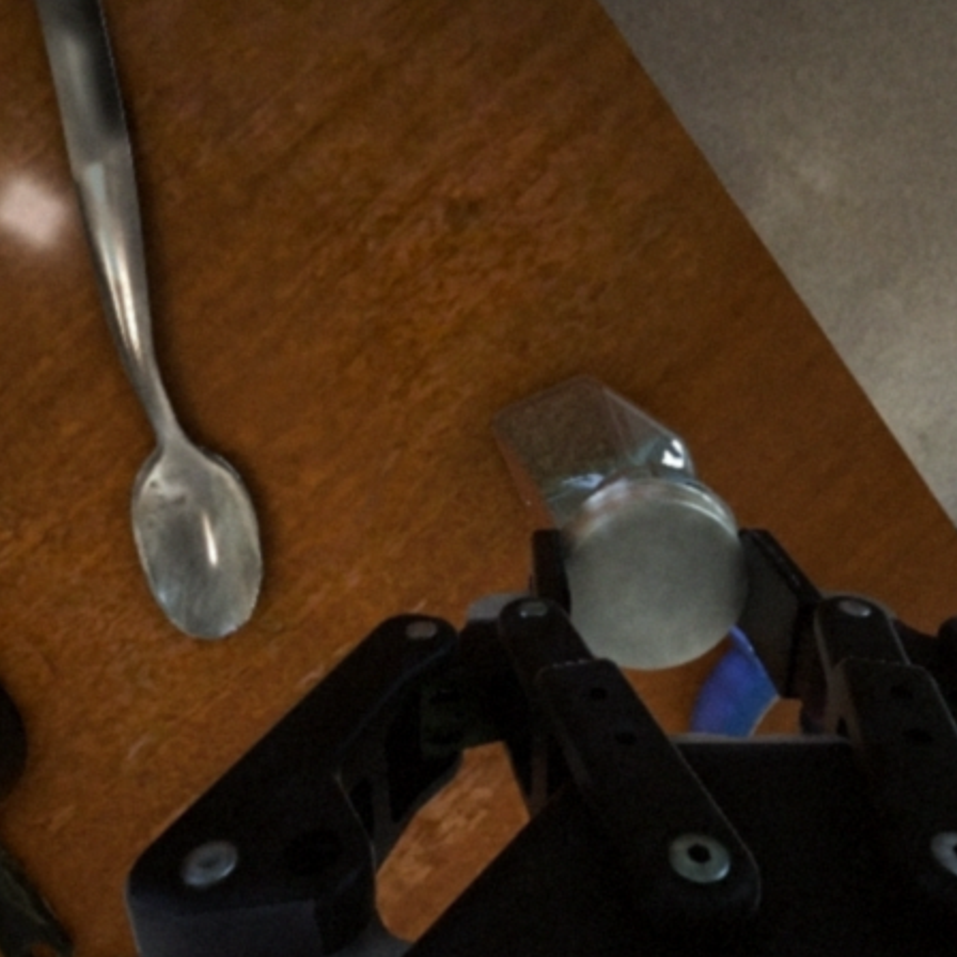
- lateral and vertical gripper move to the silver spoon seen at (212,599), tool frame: Left 13.7 cm / down 4.9 cm.
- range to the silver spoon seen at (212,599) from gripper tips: 16.3 cm.
